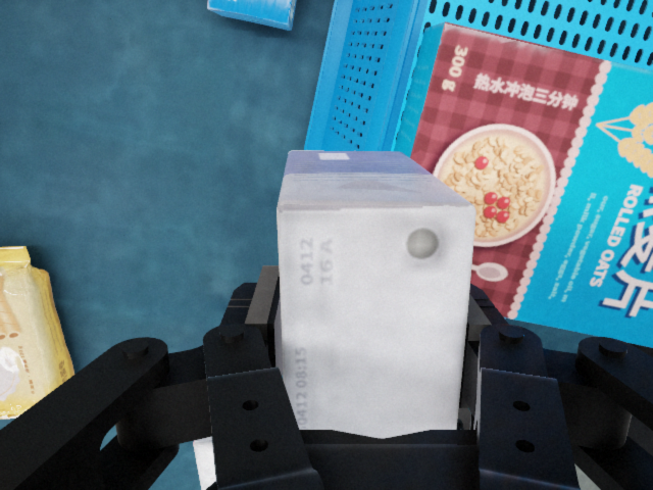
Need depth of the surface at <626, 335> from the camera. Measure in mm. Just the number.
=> 290
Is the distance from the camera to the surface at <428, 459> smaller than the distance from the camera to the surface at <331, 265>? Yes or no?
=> yes
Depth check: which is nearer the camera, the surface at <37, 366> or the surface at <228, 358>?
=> surface at <228, 358>
